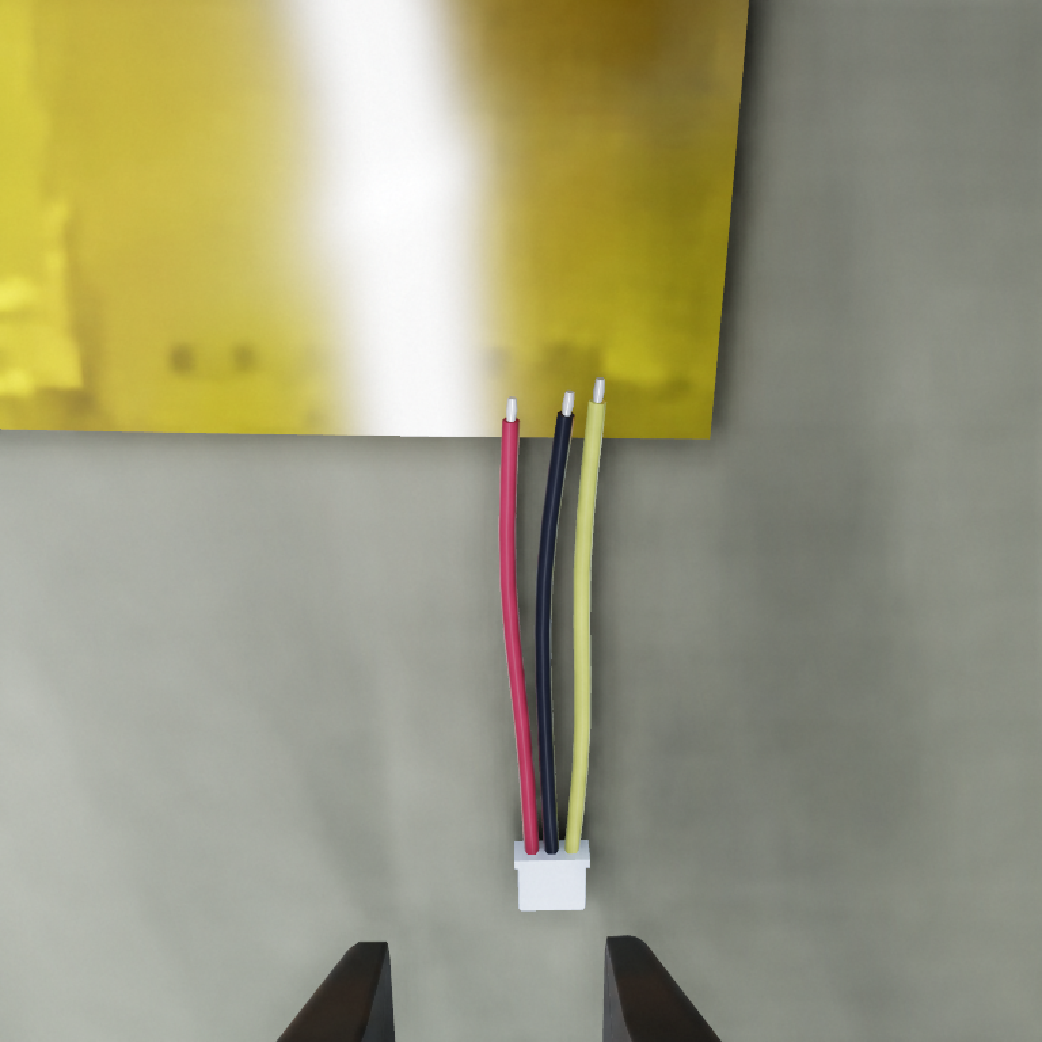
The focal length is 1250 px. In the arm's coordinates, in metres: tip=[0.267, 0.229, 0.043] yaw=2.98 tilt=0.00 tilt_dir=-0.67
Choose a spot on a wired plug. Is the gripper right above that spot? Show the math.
Wired plug: pixel (548, 860)
Going straight down, the gripper lands at: (499, 922)
Offset right in the image ≈ 0.004 m
Offset up in the image ≈ 0.010 m
Image right, in the arm's axes = (cos(yaw), sin(yaw)) = (cos(2.98), sin(2.98)) = (-0.987, 0.161)
Image up, in the arm's axes = (-sin(yaw), cos(yaw)) = (-0.161, -0.987)
Move = offset right * image right + offset up * image up = 0.004 * (-0.987, 0.161) + 0.010 * (-0.161, -0.987) = (-0.006, -0.009) m
Target = tip + move = (0.267, 0.229) + (-0.006, -0.009) = (0.261, 0.220) m
Distance to move = sqrt((-0.006)^2 + (-0.009)^2) = 0.011 m
Lined up (within 0.02 m)? 0.011 < 0.02, so yes
